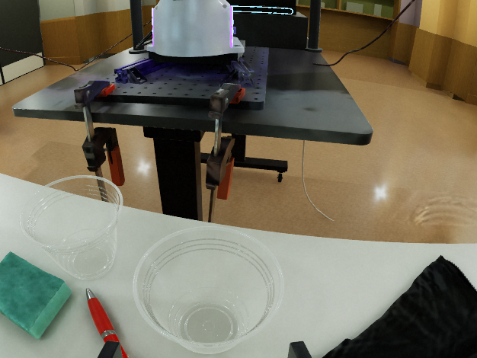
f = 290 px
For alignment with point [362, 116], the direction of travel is right.
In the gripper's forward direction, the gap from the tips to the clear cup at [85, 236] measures 0.149 m.
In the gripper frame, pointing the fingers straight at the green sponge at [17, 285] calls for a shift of 0.170 m left and 0.016 m down.
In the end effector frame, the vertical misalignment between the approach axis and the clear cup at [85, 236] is 0.017 m up.
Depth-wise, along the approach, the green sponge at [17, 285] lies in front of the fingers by 0.073 m.
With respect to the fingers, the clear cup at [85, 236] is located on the left.
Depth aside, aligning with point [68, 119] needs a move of 0.215 m left and 0.159 m up.
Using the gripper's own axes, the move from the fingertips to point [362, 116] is 0.226 m right, 0.157 m up and 0.242 m forward.
